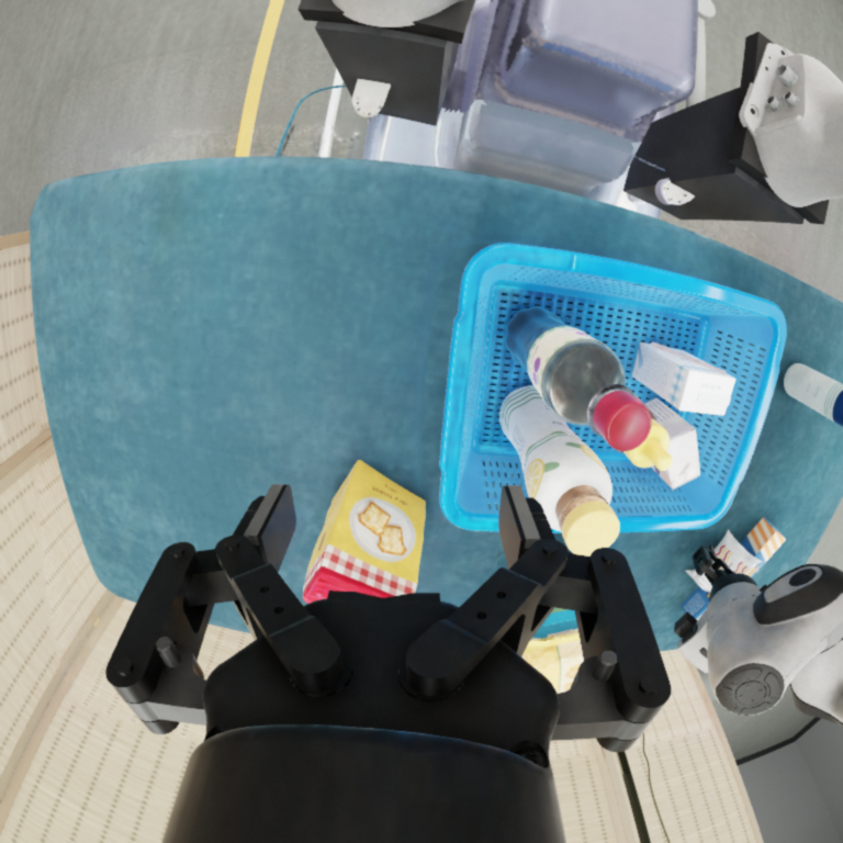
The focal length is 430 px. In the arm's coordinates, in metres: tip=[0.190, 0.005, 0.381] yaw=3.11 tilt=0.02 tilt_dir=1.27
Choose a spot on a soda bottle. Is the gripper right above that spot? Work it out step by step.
Soda bottle: pixel (564, 361)
Spot straight below the gripper: (412, 339)
Offset right in the image ≈ 0.104 m
Offset up in the image ≈ 0.026 m (as if seen from straight overhead; perspective puts the point's pixel below the landing spot)
Image right, in the arm's axes = (cos(yaw), sin(yaw)) = (cos(3.11), sin(3.11)) = (-1.000, 0.032)
Image up, in the arm's axes = (-sin(yaw), cos(yaw)) = (-0.032, -1.000)
Move = offset right * image right + offset up * image up = 0.104 * (-1.000, 0.032) + 0.026 * (-0.032, -1.000) = (-0.105, -0.023) m
Target = tip + move = (0.190, 0.005) + (-0.105, -0.023) = (0.085, -0.018) m
Distance to move = sqrt((-0.105)^2 + (-0.023)^2) = 0.107 m
Lined up (within 0.02 m)? 0.107 >= 0.02, so no
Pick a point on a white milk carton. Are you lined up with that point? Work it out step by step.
White milk carton: pixel (664, 371)
Spot straight below the gripper: (412, 339)
Offset right in the image ≈ 0.254 m
Offset up in the image ≈ -0.009 m
Image right, in the arm's axes = (cos(yaw), sin(yaw)) = (cos(3.11), sin(3.11)) = (-1.000, 0.032)
Image up, in the arm's axes = (-sin(yaw), cos(yaw)) = (-0.032, -1.000)
Move = offset right * image right + offset up * image up = 0.254 * (-1.000, 0.032) + (-0.009) * (-0.032, -1.000) = (-0.254, 0.017) m
Target = tip + move = (0.190, 0.005) + (-0.254, 0.017) = (-0.064, 0.022) m
Distance to move = sqrt((-0.254)^2 + 0.017^2) = 0.255 m
Lined up (within 0.02 m)? 0.255 >= 0.02, so no
